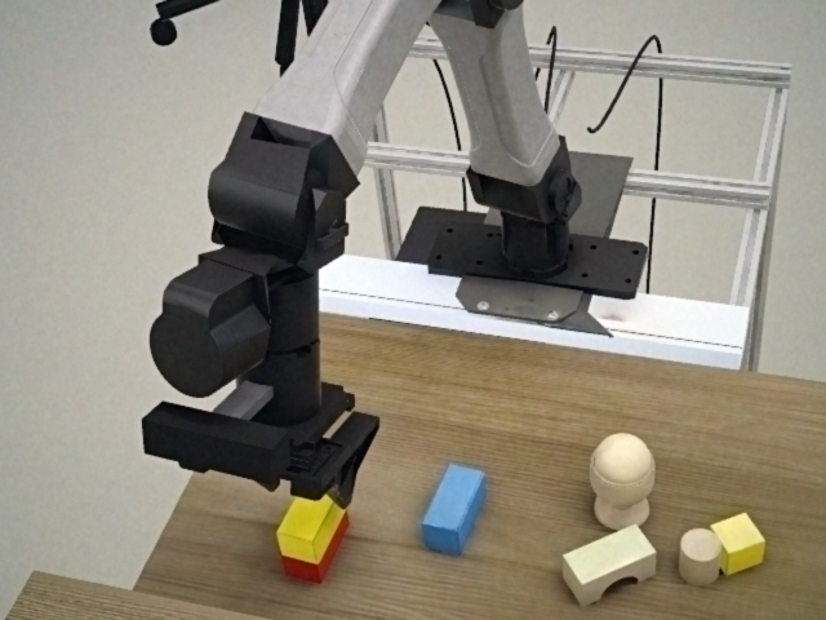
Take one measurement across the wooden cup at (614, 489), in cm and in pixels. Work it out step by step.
Physical size ≈ 4.3 cm
Edge pixels: (593, 489), (651, 489)
Apparent size = 651 - 593 = 58 px
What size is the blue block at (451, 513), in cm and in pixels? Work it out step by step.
Physical size ≈ 6.8 cm
Edge pixels: (436, 550), (470, 469)
Apparent size = √((470 - 436)² + (550 - 469)²) = 88 px
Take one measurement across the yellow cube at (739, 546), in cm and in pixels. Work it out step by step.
Physical size ≈ 3.9 cm
Edge pixels: (729, 518), (748, 568)
Apparent size = √((748 - 729)² + (568 - 518)²) = 53 px
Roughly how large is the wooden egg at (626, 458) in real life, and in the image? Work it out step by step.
Physical size ≈ 4.0 cm
Edge pixels: (595, 458), (650, 458)
Apparent size = 650 - 595 = 55 px
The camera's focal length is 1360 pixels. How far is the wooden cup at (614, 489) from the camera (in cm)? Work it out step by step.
Depth = focal length · physical size / apparent size = 1360 · 4.3 / 58 = 100.8 cm
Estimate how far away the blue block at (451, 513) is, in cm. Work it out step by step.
Depth = focal length · physical size / apparent size = 1360 · 6.8 / 88 = 105.1 cm
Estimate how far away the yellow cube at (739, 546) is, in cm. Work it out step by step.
Depth = focal length · physical size / apparent size = 1360 · 3.9 / 53 = 100.1 cm
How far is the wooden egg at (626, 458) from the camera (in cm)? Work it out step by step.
Depth = focal length · physical size / apparent size = 1360 · 4.0 / 55 = 98.9 cm
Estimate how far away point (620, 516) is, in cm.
103.8
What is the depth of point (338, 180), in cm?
85.3
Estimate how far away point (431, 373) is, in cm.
117.9
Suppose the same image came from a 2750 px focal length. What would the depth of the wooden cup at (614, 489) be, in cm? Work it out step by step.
Depth = focal length · physical size / apparent size = 2750 · 4.3 / 58 = 203.9 cm
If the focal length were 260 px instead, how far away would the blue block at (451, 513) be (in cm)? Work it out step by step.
Depth = focal length · physical size / apparent size = 260 · 6.8 / 88 = 20.1 cm
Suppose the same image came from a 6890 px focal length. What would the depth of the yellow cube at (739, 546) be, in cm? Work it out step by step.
Depth = focal length · physical size / apparent size = 6890 · 3.9 / 53 = 507.0 cm
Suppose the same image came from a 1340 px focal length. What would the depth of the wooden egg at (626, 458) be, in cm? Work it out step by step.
Depth = focal length · physical size / apparent size = 1340 · 4.0 / 55 = 97.5 cm
